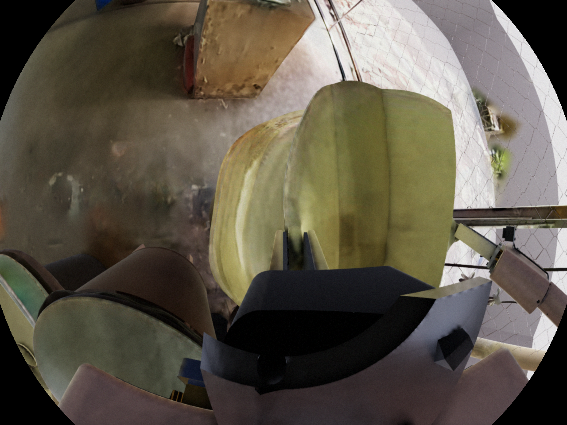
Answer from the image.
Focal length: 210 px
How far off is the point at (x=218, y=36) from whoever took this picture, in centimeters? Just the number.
54.3
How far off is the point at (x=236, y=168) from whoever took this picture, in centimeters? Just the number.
23.7
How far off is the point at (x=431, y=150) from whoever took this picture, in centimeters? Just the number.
21.6
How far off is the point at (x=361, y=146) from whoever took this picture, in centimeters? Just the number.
21.7
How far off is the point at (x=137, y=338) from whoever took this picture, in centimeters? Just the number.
19.5
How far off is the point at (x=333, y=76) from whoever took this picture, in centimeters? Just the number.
138.0
